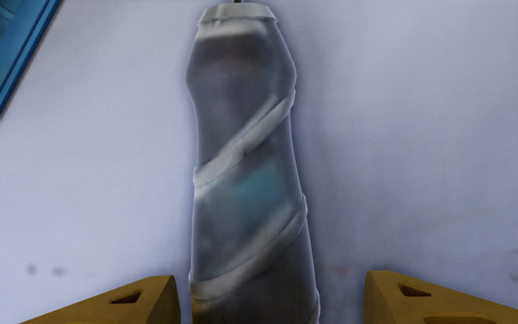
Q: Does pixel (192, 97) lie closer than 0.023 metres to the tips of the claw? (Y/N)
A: N
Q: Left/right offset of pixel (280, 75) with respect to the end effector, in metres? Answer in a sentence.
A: The sideways correction needed to align the end effector with pixel (280, 75) is 0.001 metres right.
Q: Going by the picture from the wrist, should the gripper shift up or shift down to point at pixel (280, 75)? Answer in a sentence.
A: As shown by the wrist cam, the gripper reaches pixel (280, 75) in aim by moving up.
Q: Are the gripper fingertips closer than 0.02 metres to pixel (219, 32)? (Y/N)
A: N
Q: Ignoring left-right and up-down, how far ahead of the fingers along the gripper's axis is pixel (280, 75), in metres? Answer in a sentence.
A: The remaining forward travel before the fingers are even with pixel (280, 75) is 0.006 metres.
